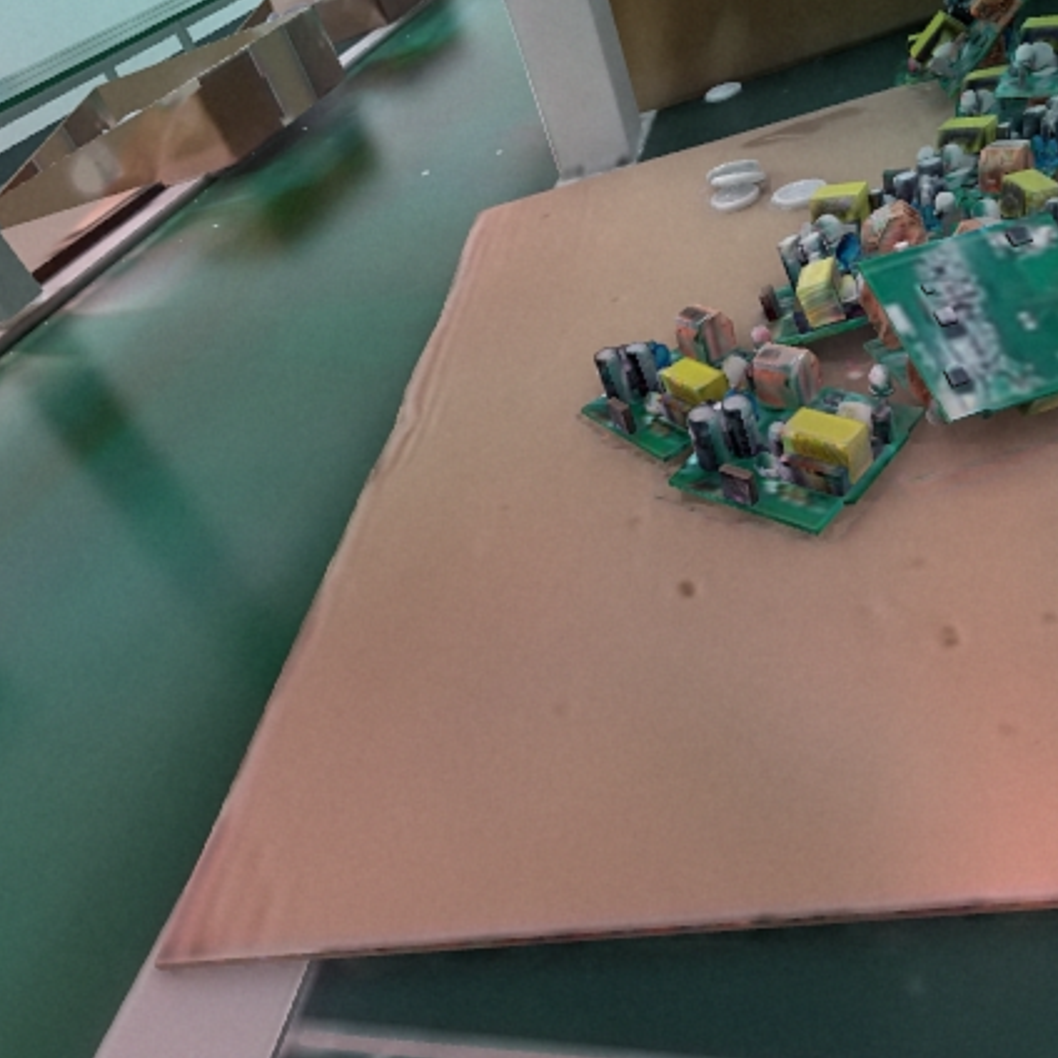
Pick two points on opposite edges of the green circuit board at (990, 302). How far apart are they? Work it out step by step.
True size ≈ 4.7 cm
Endpoints: (953, 237), (1051, 408)
Size in pixels = √((1051 − 953)² + (408 − 237)²) = 197 px
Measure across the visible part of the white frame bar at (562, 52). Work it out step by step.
True size ≈ 4.7 cm
Endpoints: (524, 64), (618, 37)
Size in pixels = √((618 − 524)² + (64 − 37)²) = 98 px
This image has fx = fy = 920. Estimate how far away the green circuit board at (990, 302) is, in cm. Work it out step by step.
Distance = focal length × true size / size in pixels = 920 × 4.7 / 197 = 21.9 cm
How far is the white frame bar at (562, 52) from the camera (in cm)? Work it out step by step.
Distance = focal length × true size / size in pixels = 920 × 4.7 / 98 = 44.1 cm
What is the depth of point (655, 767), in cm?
17.4
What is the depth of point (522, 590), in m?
0.226
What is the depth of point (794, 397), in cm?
23.6
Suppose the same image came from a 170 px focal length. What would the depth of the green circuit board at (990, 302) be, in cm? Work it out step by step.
Distance = focal length × true size / size in pixels = 170 × 4.7 / 197 = 4.1 cm
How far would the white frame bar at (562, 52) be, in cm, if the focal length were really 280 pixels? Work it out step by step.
Distance = focal length × true size / size in pixels = 280 × 4.7 / 98 = 13.4 cm
